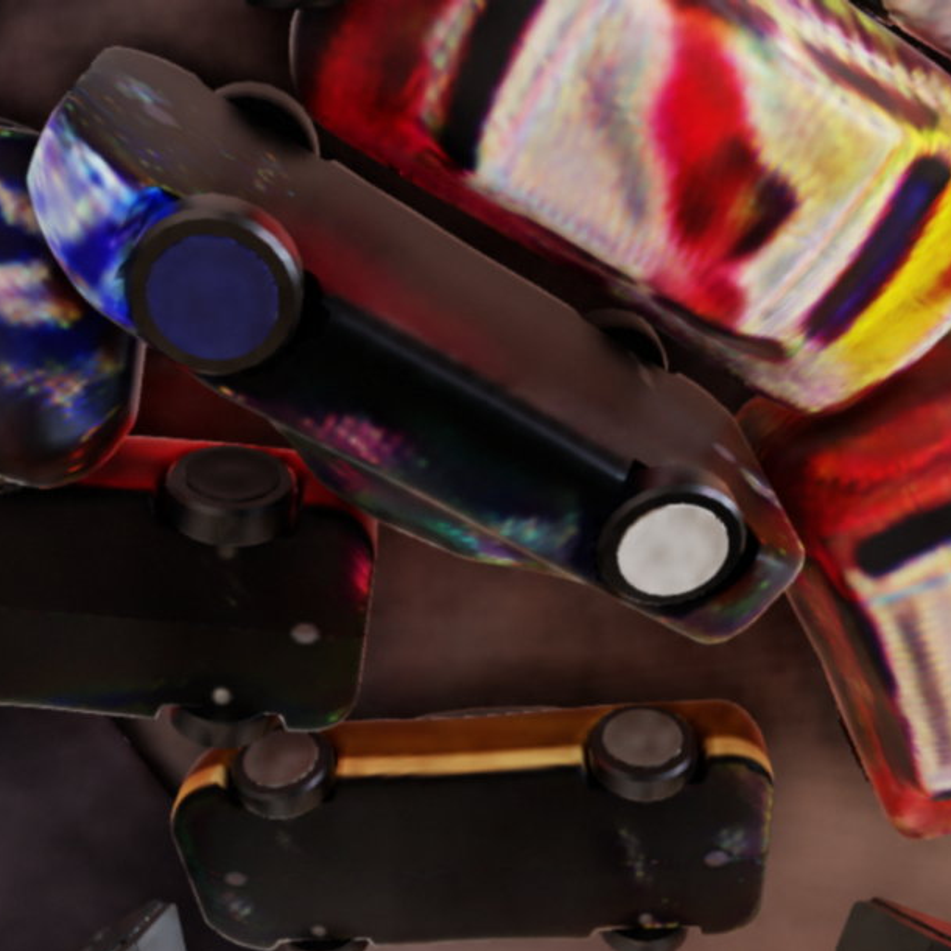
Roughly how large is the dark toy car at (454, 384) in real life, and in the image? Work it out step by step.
True span ≈ 6.4 cm
Edges: (45, 126), (782, 592)
Span in pixels = √((782 - 45)² + (592 - 126)²) = 872 px
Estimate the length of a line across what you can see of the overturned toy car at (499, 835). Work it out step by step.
True span ≈ 6.9 cm
Edges: (177, 847), (770, 826)
Span in pixels = √((770 - 177)² + (847 - 826)²) = 593 px
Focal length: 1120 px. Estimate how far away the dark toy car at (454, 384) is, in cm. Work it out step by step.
Distance = focal length × true span / span in pixels = 1120 × 6.4 / 872 = 8.2 cm
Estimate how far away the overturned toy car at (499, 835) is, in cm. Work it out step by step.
Distance = focal length × true span / span in pixels = 1120 × 6.9 / 593 = 13.0 cm
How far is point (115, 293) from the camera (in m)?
0.074
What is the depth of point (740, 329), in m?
0.088
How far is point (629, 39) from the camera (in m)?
0.074
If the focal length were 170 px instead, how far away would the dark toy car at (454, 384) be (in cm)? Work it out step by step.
Distance = focal length × true span / span in pixels = 170 × 6.4 / 872 = 1.2 cm
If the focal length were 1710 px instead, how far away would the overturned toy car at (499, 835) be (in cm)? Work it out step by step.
Distance = focal length × true span / span in pixels = 1710 × 6.9 / 593 = 19.9 cm
